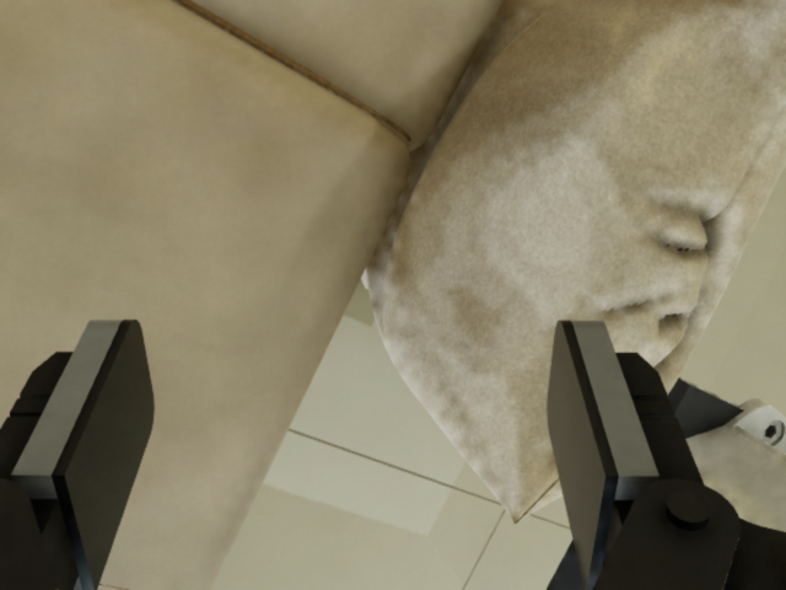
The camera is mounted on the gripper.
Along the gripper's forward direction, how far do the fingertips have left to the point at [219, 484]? 251 millimetres.
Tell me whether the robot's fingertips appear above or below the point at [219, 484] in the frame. Above.
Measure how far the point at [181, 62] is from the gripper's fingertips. 330 millimetres.
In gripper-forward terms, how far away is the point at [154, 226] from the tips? 275 millimetres.
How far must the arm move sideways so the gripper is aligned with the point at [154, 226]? 109 millimetres to the left.
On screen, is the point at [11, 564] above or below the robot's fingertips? Below.
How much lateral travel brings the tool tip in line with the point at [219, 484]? 89 millimetres to the left.
